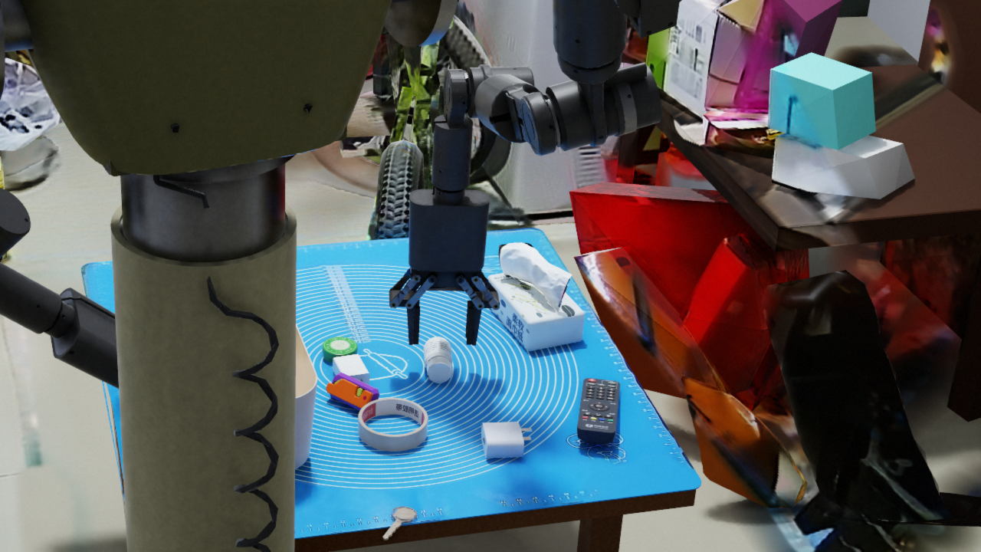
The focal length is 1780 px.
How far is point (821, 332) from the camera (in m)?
2.723
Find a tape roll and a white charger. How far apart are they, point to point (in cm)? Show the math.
Tape roll: pixel (383, 438), depth ≈ 214.0 cm
White charger: pixel (502, 442), depth ≈ 213.7 cm
Difference in the image plane ≈ 14.3 cm
Depth difference = 214.0 - 213.7 = 0.3 cm
Total distance = sqrt(difference in the image plane^2 + depth difference^2) = sqrt(14.3^2 + 0.3^2) = 14.3 cm
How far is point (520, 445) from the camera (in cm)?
214.0
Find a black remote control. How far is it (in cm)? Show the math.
Position in the image: (595, 427)
Edge pixels: (579, 408), (617, 413)
Apparent span = sqrt((617 - 579)^2 + (413 - 408)^2) = 38 px
True span ≈ 4.7 cm
Distance = focal length * true span / apparent span = 1780 * 4.7 / 38 = 220.2 cm
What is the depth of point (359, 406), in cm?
220.2
